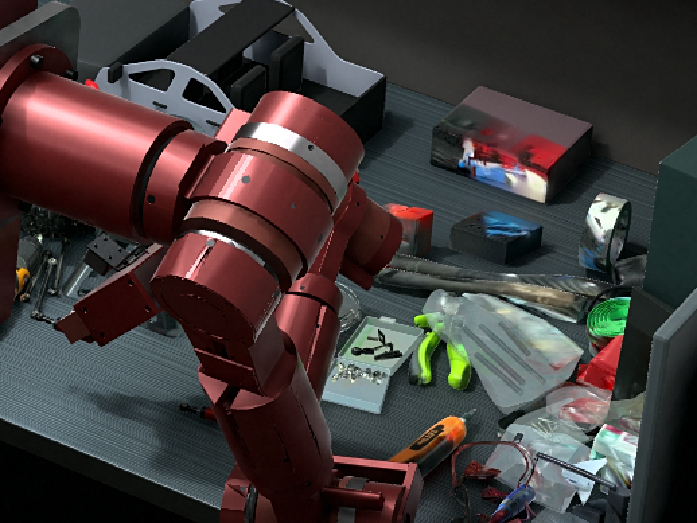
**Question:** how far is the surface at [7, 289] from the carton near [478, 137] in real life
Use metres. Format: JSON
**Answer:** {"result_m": 0.83}

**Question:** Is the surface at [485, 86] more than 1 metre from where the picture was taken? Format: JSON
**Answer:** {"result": true}

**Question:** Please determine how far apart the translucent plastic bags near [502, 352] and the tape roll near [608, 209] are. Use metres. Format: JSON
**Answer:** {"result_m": 0.22}

